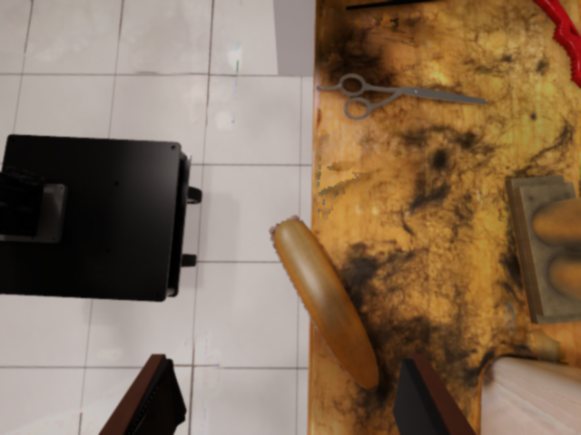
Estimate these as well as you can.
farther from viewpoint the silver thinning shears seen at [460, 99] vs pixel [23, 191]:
pixel [23, 191]
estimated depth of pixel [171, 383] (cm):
9
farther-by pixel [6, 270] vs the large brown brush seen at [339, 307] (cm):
60
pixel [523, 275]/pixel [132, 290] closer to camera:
pixel [523, 275]
